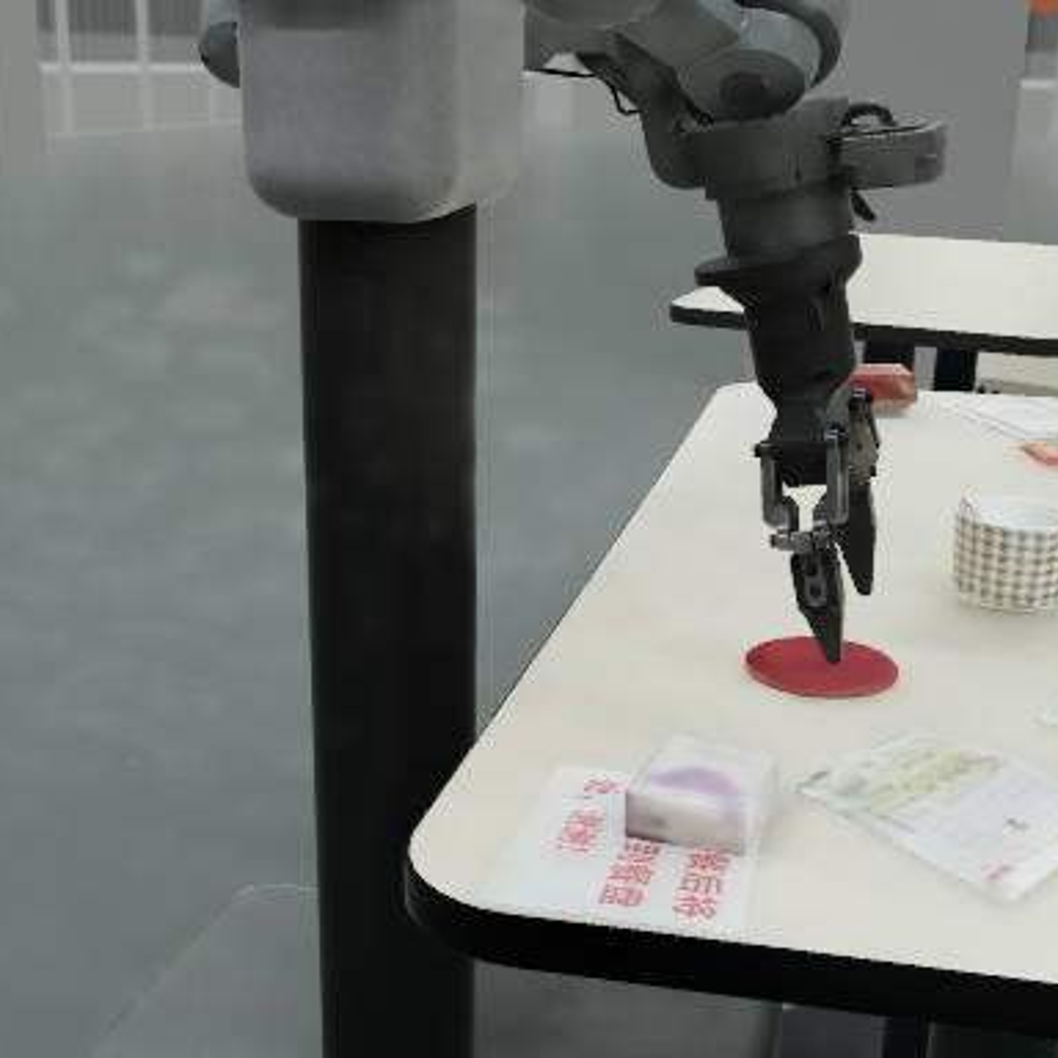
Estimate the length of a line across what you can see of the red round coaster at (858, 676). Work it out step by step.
True size ≈ 8.9 cm
Edges: (744, 661), (897, 675)
Apparent size = √((897 − 744)² + (675 − 661)²) = 154 px
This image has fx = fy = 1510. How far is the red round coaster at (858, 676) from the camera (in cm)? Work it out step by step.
Depth = focal length × true size ÷ apparent size = 1510 × 8.9 ÷ 154 = 87.3 cm
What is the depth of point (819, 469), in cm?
70.9
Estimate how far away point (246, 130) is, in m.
0.998
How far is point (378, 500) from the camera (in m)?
1.081
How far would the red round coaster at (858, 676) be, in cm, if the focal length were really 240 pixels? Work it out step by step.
Depth = focal length × true size ÷ apparent size = 240 × 8.9 ÷ 154 = 13.9 cm
